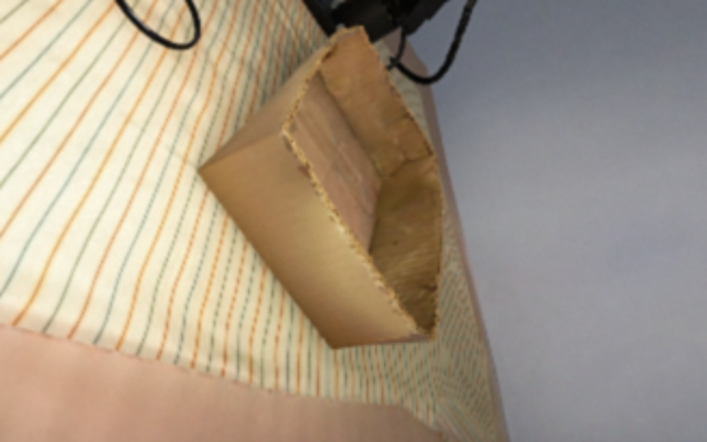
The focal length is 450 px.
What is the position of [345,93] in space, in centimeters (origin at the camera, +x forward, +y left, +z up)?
(44.5, 0.8, 13.0)

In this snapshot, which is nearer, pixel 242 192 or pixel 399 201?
pixel 242 192

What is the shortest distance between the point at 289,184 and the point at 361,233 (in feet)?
0.565

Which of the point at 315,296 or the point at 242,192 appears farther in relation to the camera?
the point at 315,296

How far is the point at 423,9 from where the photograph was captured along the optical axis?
47.3 cm

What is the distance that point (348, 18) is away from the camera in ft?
1.656

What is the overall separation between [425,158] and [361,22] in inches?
6.98

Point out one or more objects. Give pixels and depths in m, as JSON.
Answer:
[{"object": "brown cardboard box", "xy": [367, 244], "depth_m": 0.394}]

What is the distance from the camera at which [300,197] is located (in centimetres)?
22.7

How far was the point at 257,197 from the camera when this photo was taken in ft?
0.771

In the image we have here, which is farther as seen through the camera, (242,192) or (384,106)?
(384,106)

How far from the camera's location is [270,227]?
245 mm

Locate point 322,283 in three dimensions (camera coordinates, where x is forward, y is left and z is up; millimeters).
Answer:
(259, 18, -33)

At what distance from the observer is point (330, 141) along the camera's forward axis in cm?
40.3

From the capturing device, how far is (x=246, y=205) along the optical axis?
0.789 feet

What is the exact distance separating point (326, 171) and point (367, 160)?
10.2cm

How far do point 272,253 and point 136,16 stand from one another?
0.152 m

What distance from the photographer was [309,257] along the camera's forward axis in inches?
9.77
